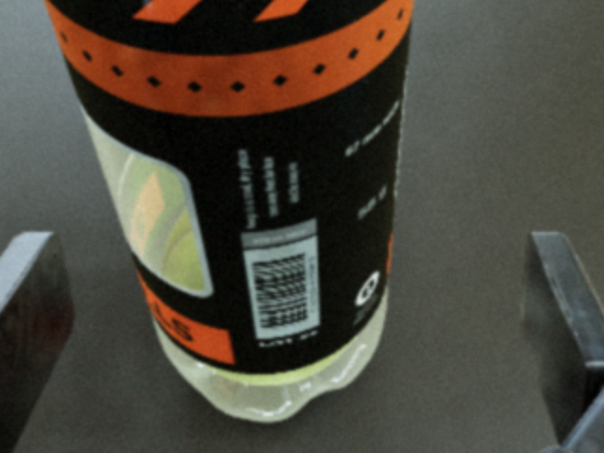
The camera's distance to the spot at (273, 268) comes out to 17.0 centimeters.
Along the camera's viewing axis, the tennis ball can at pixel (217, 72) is 12.2 centimeters out.
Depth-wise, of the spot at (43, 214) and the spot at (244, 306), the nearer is the spot at (244, 306).
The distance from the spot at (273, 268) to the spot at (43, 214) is 16.5 centimeters.
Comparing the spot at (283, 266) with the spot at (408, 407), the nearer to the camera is the spot at (283, 266).
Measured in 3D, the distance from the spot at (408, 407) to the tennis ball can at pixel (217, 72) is 16.2 centimeters.
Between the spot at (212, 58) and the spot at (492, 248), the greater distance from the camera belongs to the spot at (492, 248).
